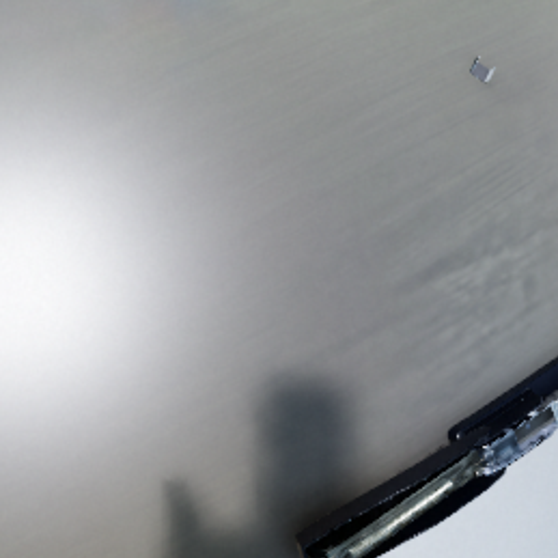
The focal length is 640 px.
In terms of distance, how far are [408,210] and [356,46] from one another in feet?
0.313

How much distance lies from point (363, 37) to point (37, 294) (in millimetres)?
226

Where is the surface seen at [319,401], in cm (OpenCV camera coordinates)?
(2.1, 6.1, 31.5)

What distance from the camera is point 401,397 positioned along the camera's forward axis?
326 millimetres

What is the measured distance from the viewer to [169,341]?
301 millimetres

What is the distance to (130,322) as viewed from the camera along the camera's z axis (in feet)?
0.977

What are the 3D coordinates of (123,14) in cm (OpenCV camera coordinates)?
(-7.9, -14.3, 31.3)

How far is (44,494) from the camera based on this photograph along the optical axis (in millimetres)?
280

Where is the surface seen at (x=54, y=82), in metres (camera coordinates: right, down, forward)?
(-0.112, -0.102, 0.301)

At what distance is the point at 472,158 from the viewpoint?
1.147 feet

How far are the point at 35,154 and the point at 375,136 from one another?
0.588 feet

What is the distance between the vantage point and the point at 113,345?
0.967 feet

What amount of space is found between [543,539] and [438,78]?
1.140m

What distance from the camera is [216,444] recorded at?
0.990 feet

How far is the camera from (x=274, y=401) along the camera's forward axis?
1.018 ft

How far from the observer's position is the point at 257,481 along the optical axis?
0.305m

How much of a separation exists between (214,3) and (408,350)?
212mm
